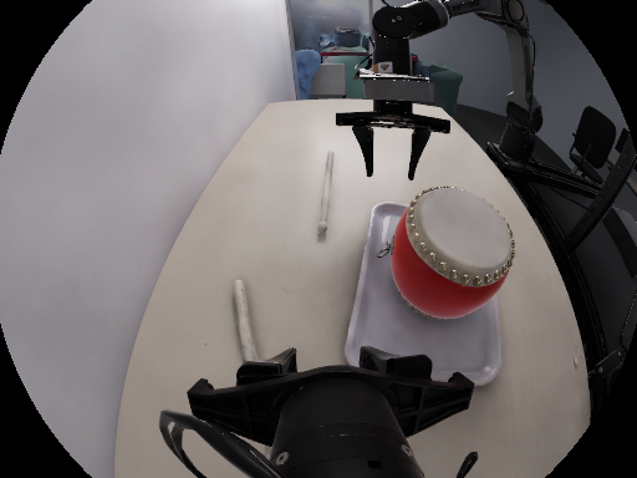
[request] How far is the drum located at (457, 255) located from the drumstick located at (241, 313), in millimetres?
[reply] 233
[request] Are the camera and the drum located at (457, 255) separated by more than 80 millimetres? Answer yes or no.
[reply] yes
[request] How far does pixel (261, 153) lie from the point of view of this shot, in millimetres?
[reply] 505
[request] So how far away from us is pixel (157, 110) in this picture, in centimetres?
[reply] 25.6
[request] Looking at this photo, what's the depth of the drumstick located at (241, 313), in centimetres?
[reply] 24.6
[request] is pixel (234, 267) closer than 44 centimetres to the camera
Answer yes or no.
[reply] yes
